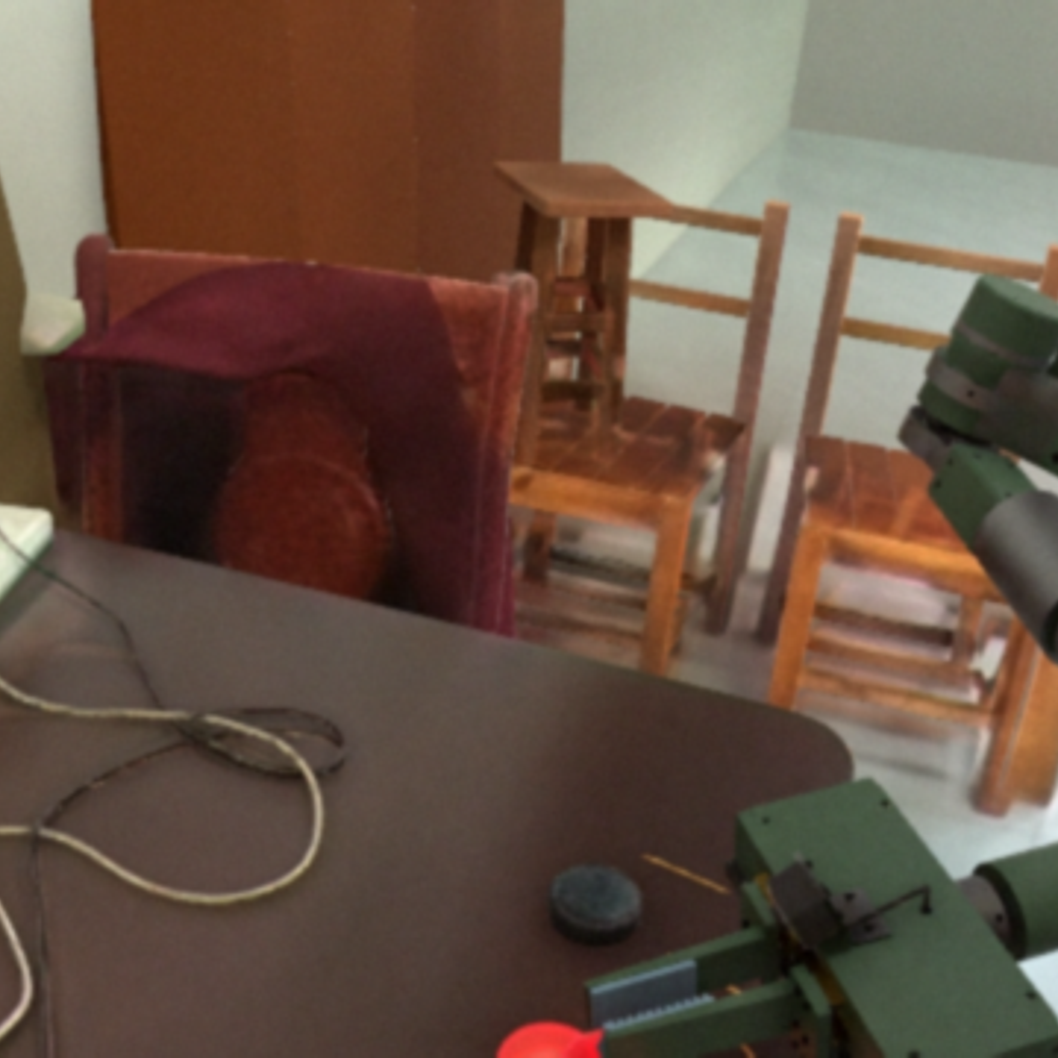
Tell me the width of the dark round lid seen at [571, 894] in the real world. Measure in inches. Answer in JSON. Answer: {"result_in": 2.0}
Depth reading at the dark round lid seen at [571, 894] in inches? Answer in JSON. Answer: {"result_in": 29.2}
